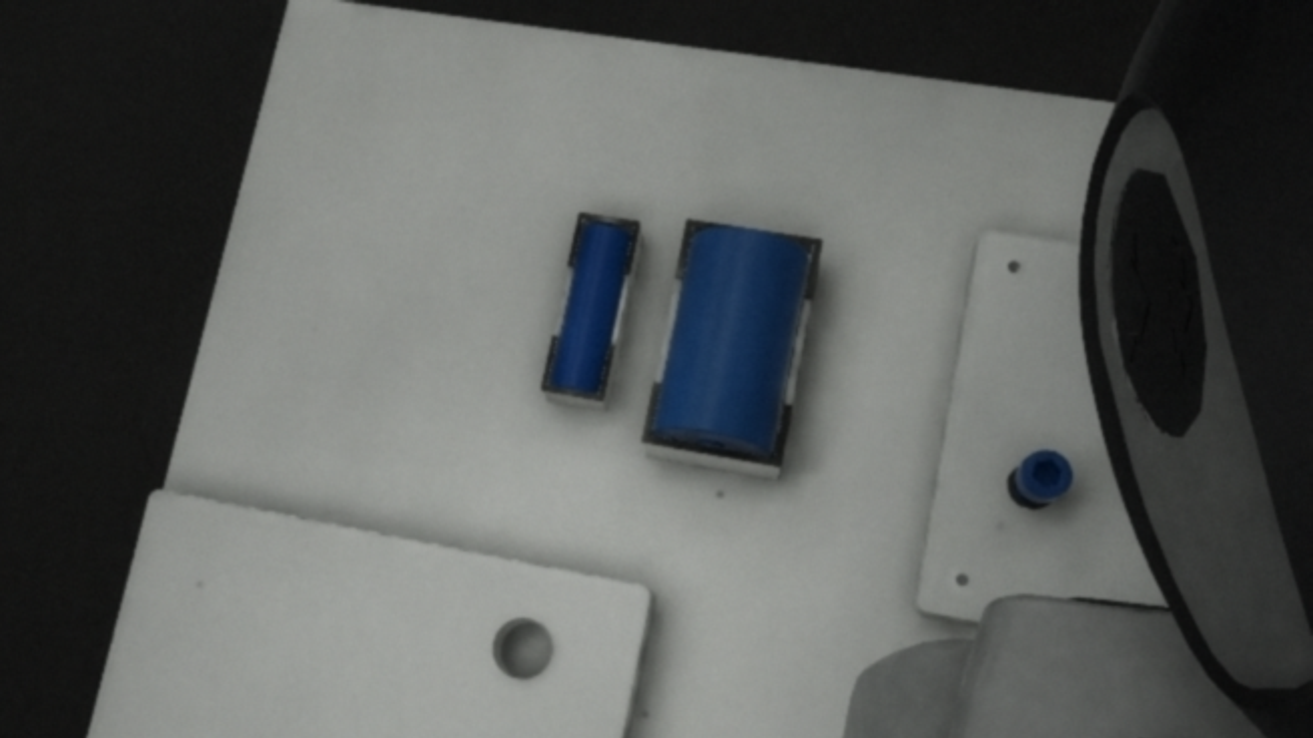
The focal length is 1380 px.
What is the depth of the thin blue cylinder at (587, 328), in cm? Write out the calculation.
Actual size ≈ 4.9 cm
Endpoints: (575, 389), (609, 227)
Size in the image = √((609 - 575)² + (389 - 227)²) = 166 px
Distance from the camera = focal length · actual size / size in the image = 1380 · 4.9 / 166 = 40.7 cm
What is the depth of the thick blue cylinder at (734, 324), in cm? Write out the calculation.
Actual size ≈ 6.0 cm
Endpoints: (711, 446), (753, 228)
Size in the image = √((753 - 711)² + (446 - 228)²) = 222 px
Distance from the camera = focal length · actual size / size in the image = 1380 · 6.0 / 222 = 37.3 cm
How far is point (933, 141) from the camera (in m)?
0.406
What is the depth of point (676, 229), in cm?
41.2
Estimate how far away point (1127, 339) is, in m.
0.175
